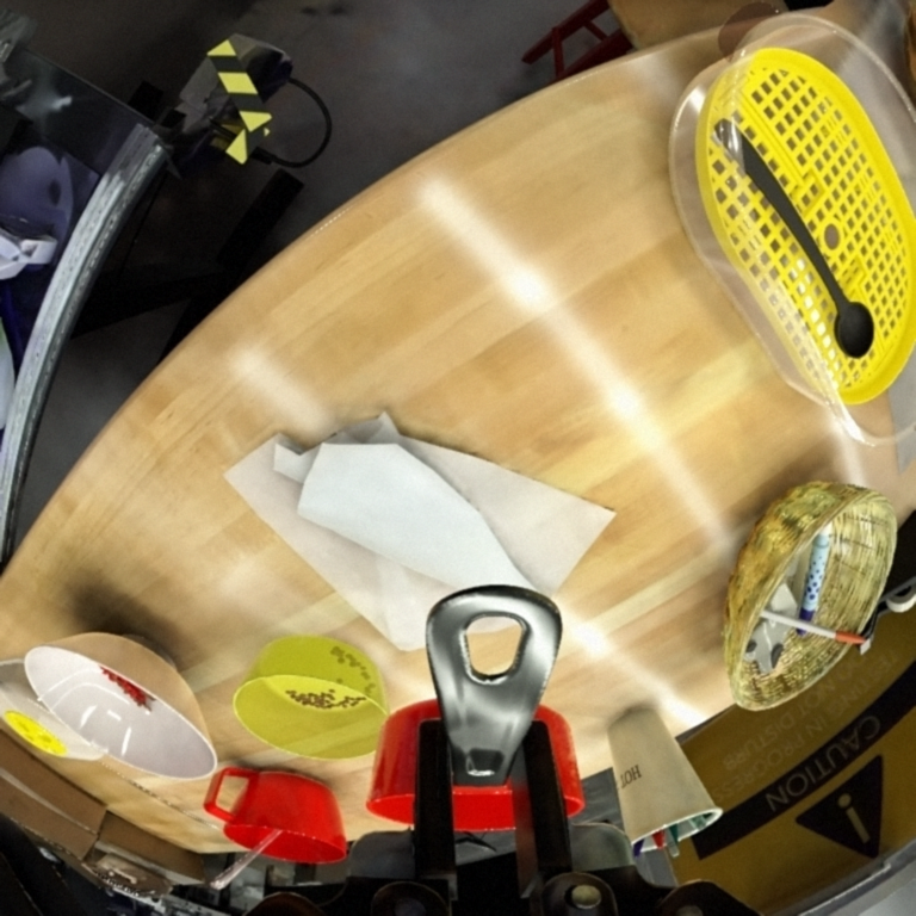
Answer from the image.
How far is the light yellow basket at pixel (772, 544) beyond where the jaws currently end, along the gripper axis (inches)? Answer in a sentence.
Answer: Along the tool axis, the light yellow basket at pixel (772, 544) sits beyond the tool tip by 6 inches.
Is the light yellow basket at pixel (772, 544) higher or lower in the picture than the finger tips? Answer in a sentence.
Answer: In the picture, the light yellow basket at pixel (772, 544) appears higher than the finger tips.
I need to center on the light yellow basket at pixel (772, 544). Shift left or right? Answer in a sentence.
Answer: Aligning the TCP with the light yellow basket at pixel (772, 544) requires a shift to the right.
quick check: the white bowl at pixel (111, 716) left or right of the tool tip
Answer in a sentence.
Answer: With respect to the fingers, the white bowl at pixel (111, 716) is located on the left.
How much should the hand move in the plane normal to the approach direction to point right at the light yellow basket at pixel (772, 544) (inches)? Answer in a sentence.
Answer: To line the gripper up with the light yellow basket at pixel (772, 544) in its own frame, it should move 8 inches to the right and 2 inches down.
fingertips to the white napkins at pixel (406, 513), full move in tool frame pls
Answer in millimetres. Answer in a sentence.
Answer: Measured from the fingertips in gripper coordinates, the white napkins at pixel (406, 513) lies 34 millimetres to the left, 27 millimetres down and 161 millimetres forward.
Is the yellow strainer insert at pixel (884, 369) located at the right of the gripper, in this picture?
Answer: yes
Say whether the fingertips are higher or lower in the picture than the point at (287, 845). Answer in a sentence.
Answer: The fingertips are higher in the picture.
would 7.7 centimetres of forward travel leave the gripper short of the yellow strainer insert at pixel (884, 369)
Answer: yes
